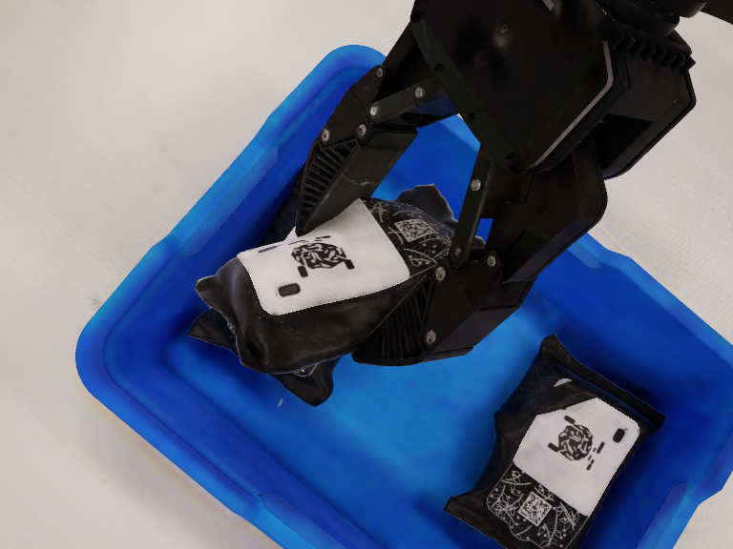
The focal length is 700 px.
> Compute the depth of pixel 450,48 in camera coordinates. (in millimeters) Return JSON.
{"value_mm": 229}
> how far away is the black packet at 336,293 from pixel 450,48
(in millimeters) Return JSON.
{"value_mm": 110}
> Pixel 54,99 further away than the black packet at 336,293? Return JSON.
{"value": true}
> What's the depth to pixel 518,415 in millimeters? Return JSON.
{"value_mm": 427}
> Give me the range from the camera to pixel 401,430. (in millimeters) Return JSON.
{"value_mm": 437}
